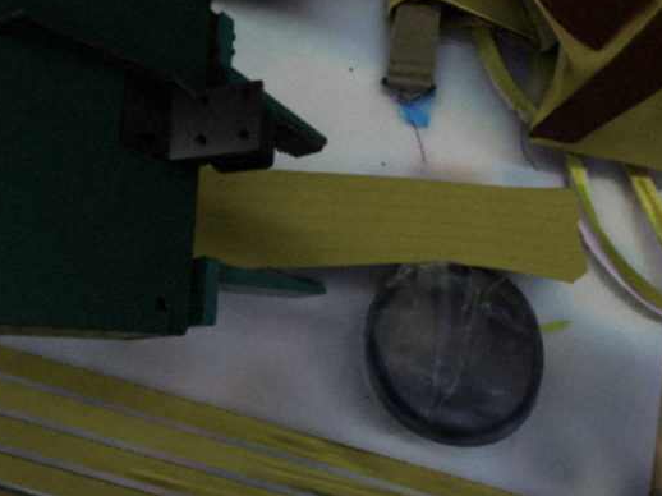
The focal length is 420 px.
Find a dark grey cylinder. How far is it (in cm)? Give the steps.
Position in the image: (421, 348)
Edges: (359, 337), (543, 369)
Size in pixels = √((543 − 359)² + (369 − 337)²) = 187 px
True size ≈ 10.3 cm
Distance = focal length × true size / size in pixels = 420 × 10.3 / 187 = 23.1 cm
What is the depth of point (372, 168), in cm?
32.0
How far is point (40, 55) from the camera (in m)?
0.124
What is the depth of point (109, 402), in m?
0.263
